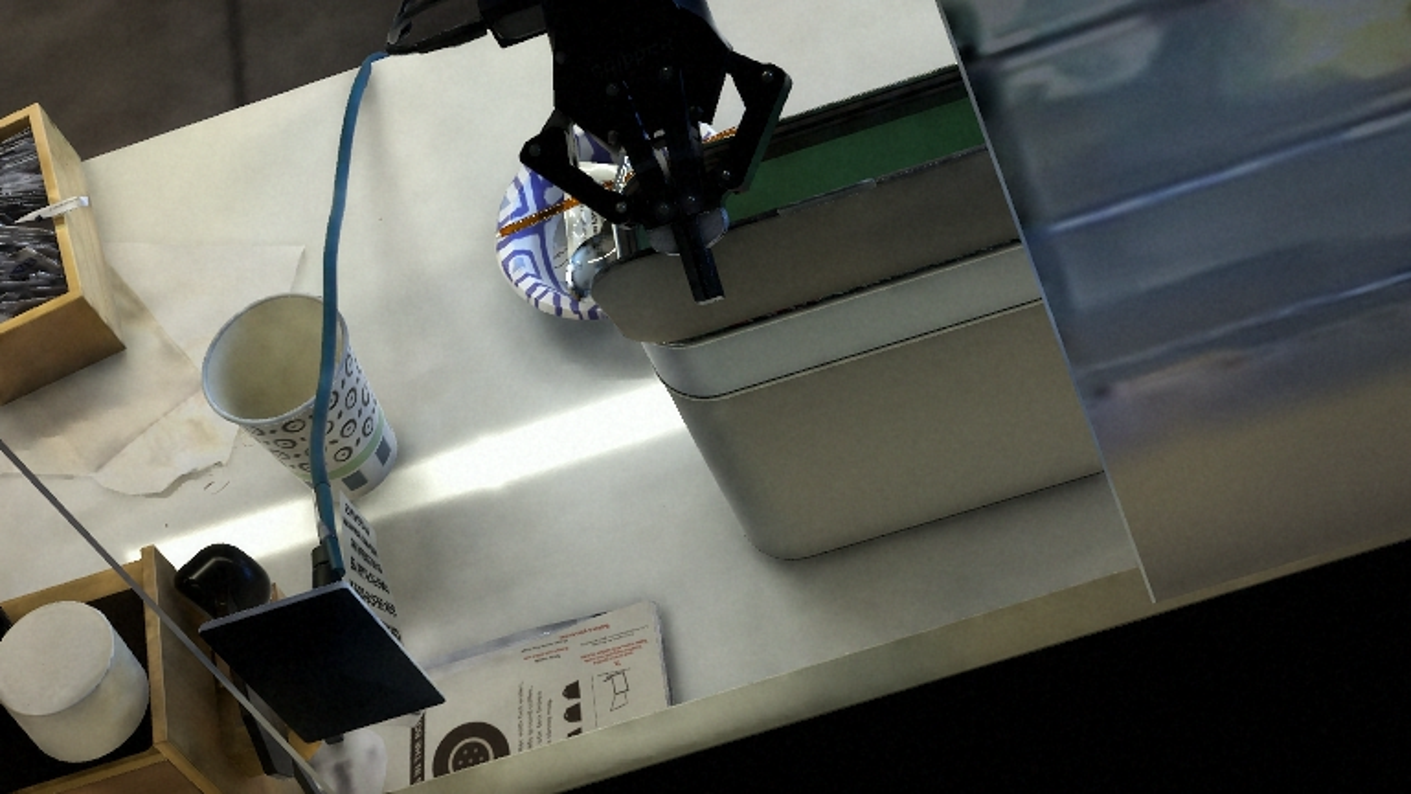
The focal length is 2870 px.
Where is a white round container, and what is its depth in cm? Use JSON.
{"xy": [78, 642], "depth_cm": 137.4}
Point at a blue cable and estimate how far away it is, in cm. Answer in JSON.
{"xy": [331, 313], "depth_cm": 157.9}
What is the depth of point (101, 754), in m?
1.385
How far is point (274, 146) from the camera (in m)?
1.849
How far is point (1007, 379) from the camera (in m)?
1.455
